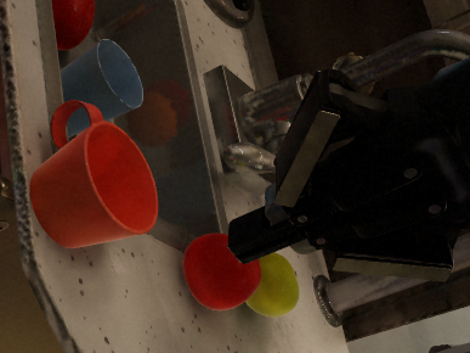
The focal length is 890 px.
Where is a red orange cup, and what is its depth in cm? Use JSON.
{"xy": [84, 169], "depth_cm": 40.9}
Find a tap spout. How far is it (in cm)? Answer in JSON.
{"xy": [360, 72], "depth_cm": 62.5}
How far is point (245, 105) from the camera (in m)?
0.655
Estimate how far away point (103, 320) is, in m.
0.450
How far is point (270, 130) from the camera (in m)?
0.647
